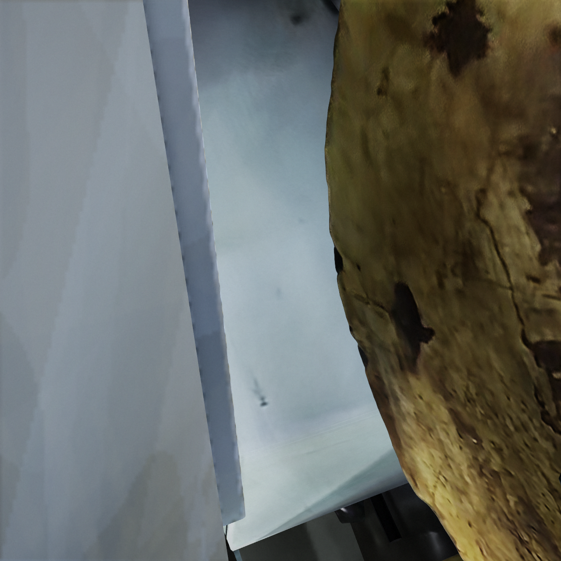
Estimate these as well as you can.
Camera distance of point [218, 538]? Roughly 3.2 inches.
I'd like to know the distance between point [201, 179] and point [431, 270]. Roughly 14.3 inches.
Can you estimate how far point [378, 40] is from point [202, 205]? Roughly 14.9 inches.
If you measured straight from point [220, 391] to point [218, 538] with a ruler, what would you get? Roughly 1.8 inches.
